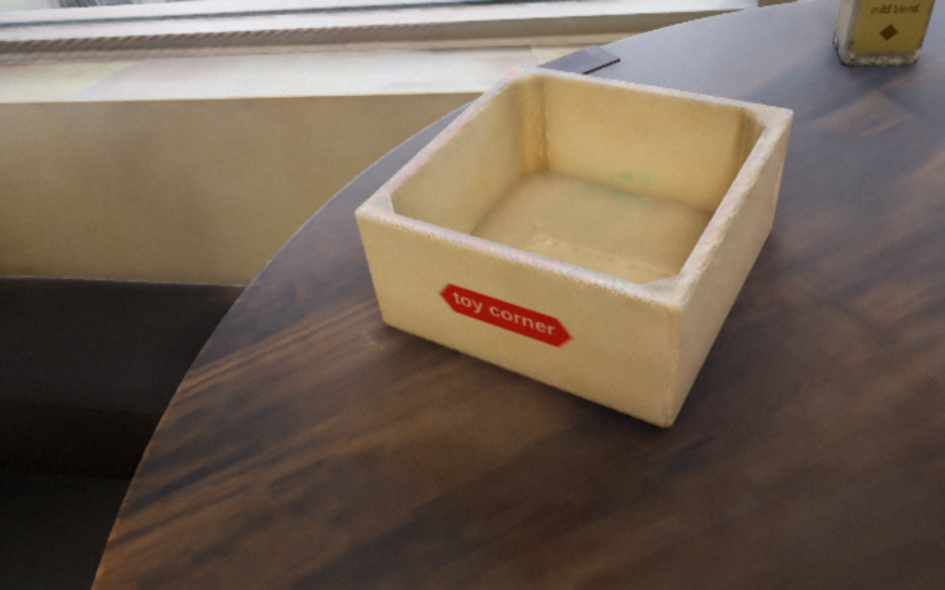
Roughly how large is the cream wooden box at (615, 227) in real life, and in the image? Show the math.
True size ≈ 14.3 cm
Opposite edges: (418, 154), (746, 276)
Size in pixels = √((746 - 418)² + (276 - 154)²) = 350 px
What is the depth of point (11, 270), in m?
1.310
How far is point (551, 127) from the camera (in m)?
0.380
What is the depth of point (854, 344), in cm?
30.1
